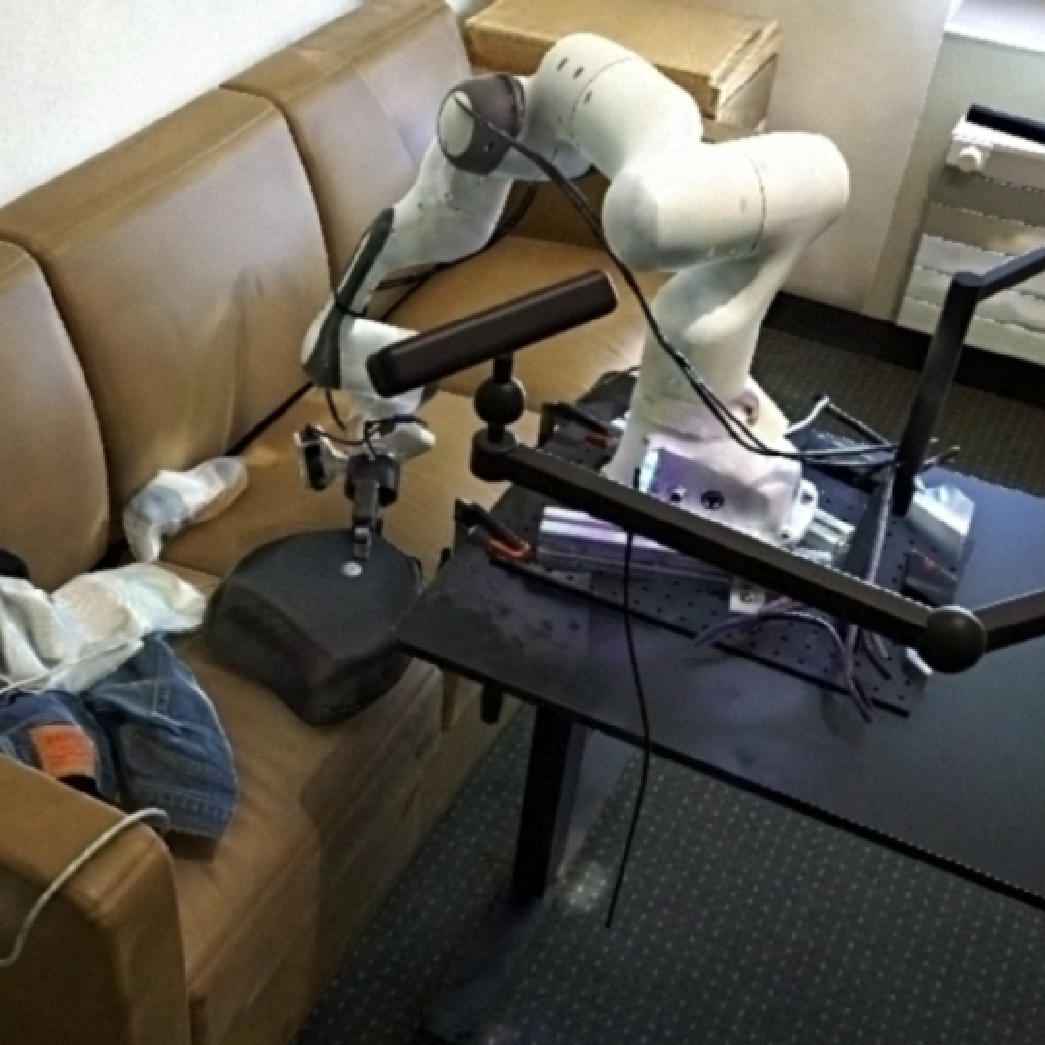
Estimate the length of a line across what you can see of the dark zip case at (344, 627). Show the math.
Real span ≈ 25.1 cm
Endpoints: (248, 553), (403, 673)
Apparent span = √((403 - 248)² + (673 - 553)²) = 196 px
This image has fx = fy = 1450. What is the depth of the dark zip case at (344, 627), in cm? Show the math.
Distance from the camera = focal length · real span / apparent span = 1450 · 25.1 / 196 = 185.7 cm
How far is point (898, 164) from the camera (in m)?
3.12
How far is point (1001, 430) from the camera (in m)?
3.18
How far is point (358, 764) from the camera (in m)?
1.77
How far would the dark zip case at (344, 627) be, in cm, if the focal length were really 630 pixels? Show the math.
Distance from the camera = focal length · real span / apparent span = 630 · 25.1 / 196 = 80.7 cm
